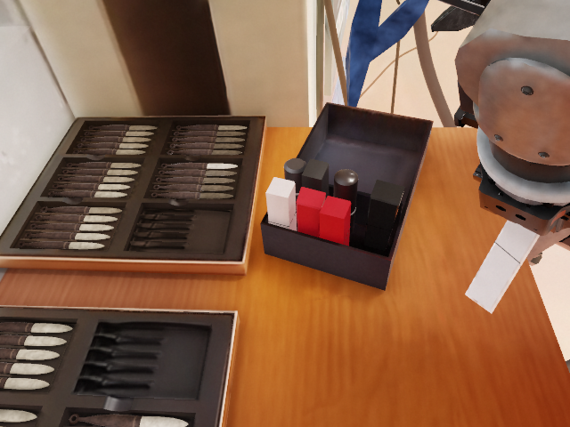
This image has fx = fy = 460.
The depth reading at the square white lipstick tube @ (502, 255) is 0.298 meters.
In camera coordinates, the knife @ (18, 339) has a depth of 0.376 meters.
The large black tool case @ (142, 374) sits 0.356 meters from the camera.
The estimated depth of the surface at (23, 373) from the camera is 0.358 meters.
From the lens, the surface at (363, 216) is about 0.447 meters away.
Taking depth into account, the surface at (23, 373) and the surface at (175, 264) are 0.144 meters apart.
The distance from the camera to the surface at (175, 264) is 0.420 meters.
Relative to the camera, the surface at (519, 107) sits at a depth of 0.150 meters.
